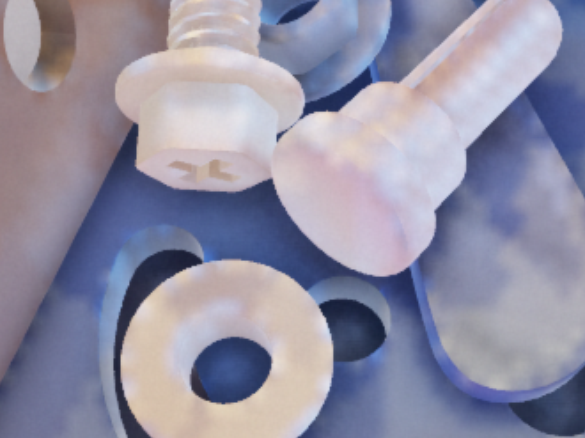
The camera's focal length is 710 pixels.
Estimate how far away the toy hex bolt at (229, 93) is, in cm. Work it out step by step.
True size ≈ 3.1 cm
Edge pixels: (115, 93), (302, 93)
Apparent size = 302 - 115 = 187 px
Depth = focal length * true size / apparent size = 710 * 3.1 / 187 = 11.8 cm
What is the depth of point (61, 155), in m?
0.126
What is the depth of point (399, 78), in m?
0.129
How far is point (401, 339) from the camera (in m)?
0.118
